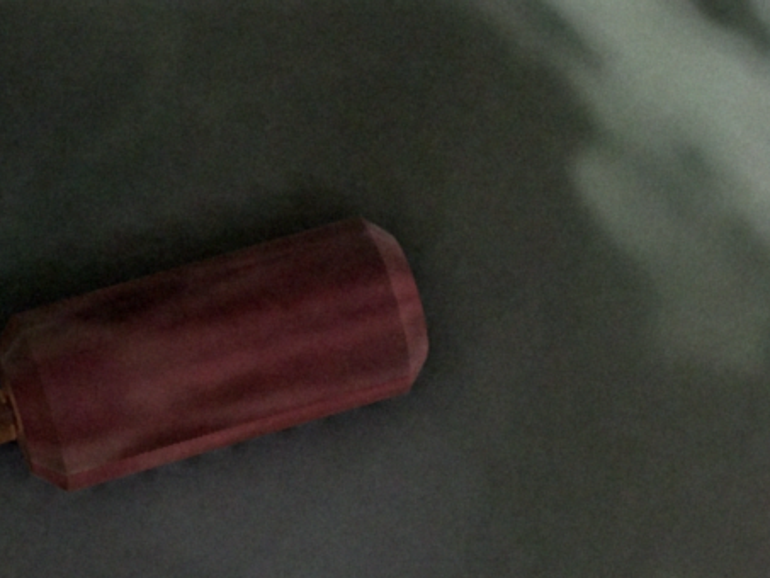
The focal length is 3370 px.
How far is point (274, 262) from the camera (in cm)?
37.1
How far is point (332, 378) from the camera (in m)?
0.372
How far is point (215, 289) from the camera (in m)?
0.369
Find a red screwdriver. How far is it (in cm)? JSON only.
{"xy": [102, 402], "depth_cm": 36.5}
